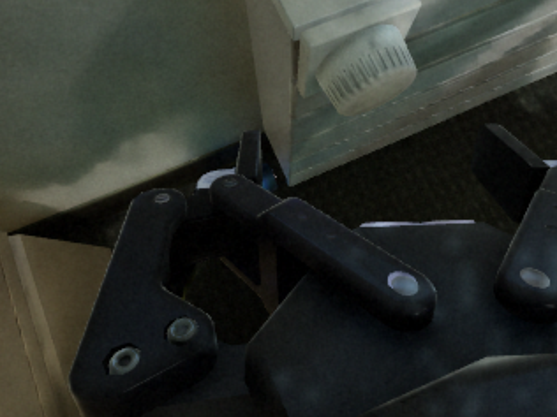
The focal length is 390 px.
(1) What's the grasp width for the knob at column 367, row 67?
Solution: About 0.060 metres.
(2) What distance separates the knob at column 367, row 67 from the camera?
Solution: About 0.242 metres.
